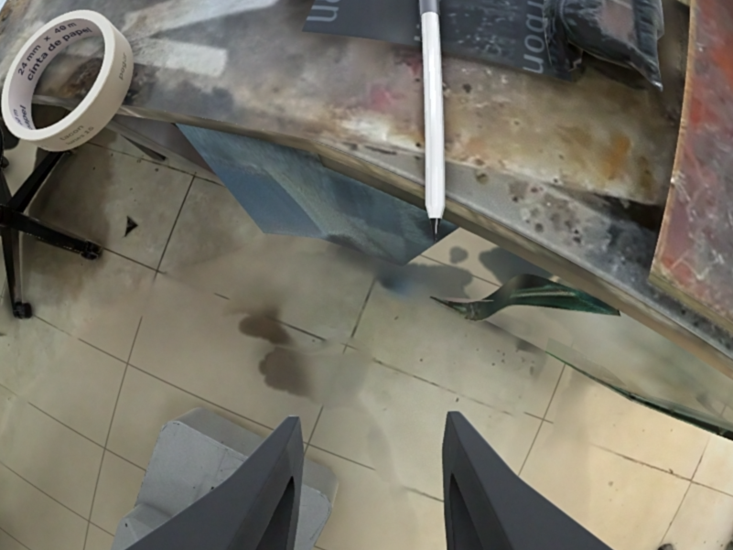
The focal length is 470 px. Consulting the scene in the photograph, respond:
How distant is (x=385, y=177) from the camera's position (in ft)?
0.869

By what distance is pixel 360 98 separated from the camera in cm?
25.7

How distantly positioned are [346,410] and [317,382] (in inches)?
4.67

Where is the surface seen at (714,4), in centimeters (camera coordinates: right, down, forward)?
(24.0, -19.1, 22.8)

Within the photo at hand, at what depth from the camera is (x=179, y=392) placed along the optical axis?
4.484 feet

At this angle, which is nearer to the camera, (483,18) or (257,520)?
(257,520)

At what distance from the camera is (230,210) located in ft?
4.613

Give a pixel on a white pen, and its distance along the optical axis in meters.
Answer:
[434,43], 0.247 meters

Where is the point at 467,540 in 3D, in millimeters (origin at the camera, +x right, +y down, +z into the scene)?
(22, 56, 88)

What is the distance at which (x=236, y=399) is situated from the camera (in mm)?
1360

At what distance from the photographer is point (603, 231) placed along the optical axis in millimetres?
247

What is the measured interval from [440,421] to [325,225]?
100.6 centimetres

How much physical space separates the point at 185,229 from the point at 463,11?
4.290 feet

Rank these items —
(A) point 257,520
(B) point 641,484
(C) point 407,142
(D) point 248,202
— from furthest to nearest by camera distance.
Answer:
(B) point 641,484, (D) point 248,202, (C) point 407,142, (A) point 257,520

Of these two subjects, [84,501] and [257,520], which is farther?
[84,501]

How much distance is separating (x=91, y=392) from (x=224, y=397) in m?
0.499

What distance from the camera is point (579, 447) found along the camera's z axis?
4.317ft

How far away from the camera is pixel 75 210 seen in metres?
1.427
